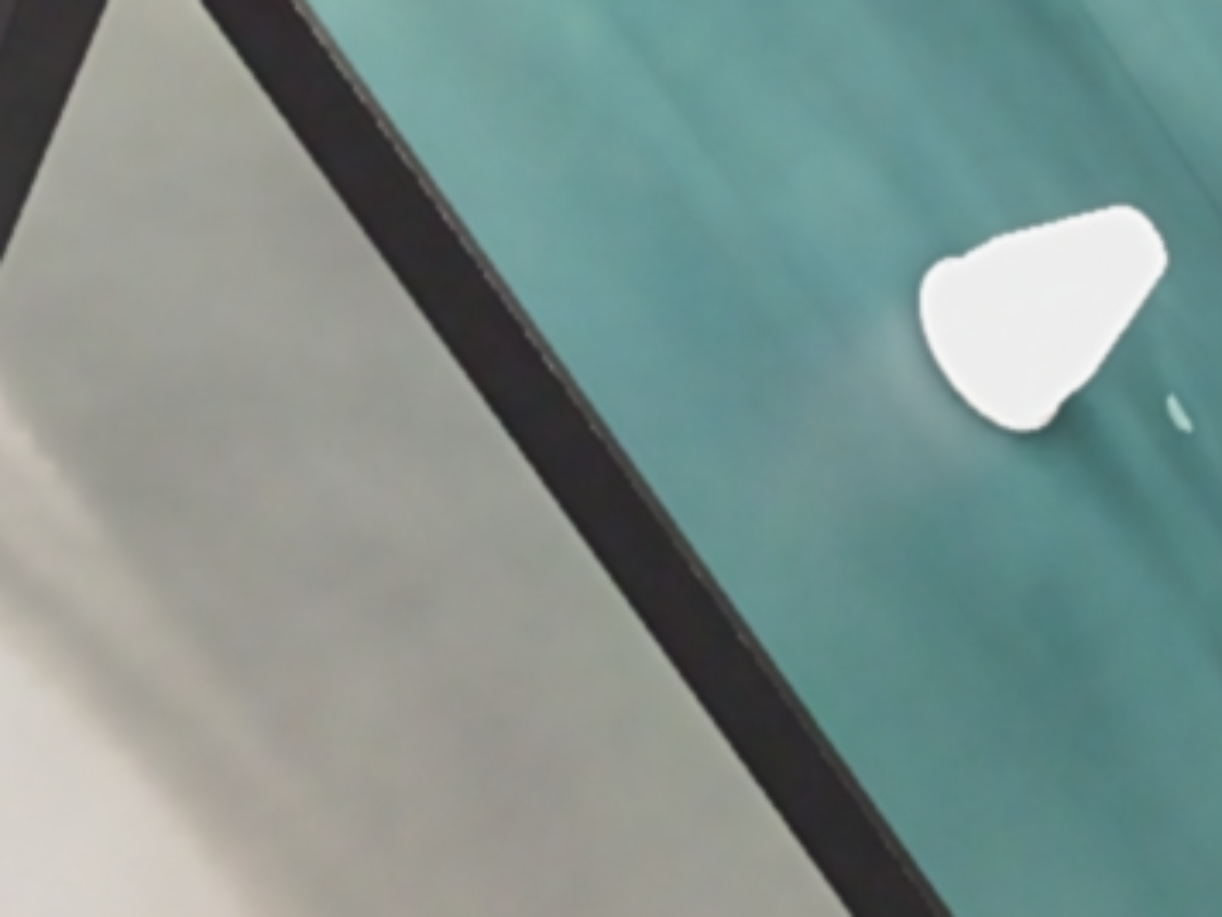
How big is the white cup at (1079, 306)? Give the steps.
True size ~ 9.0 cm
Edge pixels: (940, 366), (1163, 270)
Size in pixels = sqrt((1163 - 940)**2 + (366 - 270)**2) = 243 px
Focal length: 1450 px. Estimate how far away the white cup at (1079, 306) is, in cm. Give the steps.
Distance from the camera = focal length * true size / size in pixels = 1450 * 9.0 / 243 = 53.7 cm
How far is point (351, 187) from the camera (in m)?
0.46
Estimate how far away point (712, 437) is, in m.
0.49
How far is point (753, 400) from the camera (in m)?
0.51
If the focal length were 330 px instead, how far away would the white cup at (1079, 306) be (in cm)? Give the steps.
Distance from the camera = focal length * true size / size in pixels = 330 * 9.0 / 243 = 12.2 cm
